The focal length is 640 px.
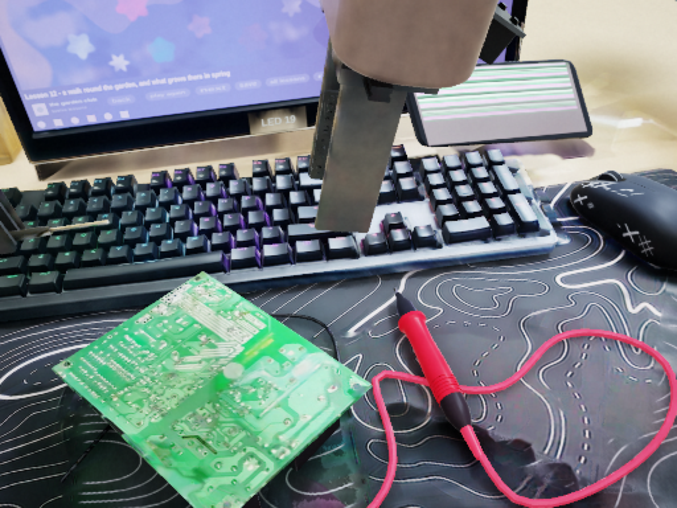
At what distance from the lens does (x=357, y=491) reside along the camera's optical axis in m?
0.356

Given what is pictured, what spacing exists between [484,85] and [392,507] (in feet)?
1.186

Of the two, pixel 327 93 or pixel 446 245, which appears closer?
pixel 327 93

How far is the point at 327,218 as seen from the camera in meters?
0.295

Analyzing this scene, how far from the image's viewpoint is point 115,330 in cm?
38.6

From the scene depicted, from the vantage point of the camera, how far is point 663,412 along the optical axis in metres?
0.386

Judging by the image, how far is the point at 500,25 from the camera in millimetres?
255

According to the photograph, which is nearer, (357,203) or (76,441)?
(357,203)

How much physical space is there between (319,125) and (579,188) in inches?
11.75

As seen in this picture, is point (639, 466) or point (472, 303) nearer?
point (639, 466)

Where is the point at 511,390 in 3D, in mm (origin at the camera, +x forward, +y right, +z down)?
(401, 109, 86)

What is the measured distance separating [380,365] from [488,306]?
0.095m

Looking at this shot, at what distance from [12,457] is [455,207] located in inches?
13.99

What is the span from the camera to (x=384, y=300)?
462mm

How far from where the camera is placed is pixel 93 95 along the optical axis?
1.701 ft

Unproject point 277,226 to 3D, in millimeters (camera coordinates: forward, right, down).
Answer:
(488, -47, -21)

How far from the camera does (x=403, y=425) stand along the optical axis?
38.6 cm
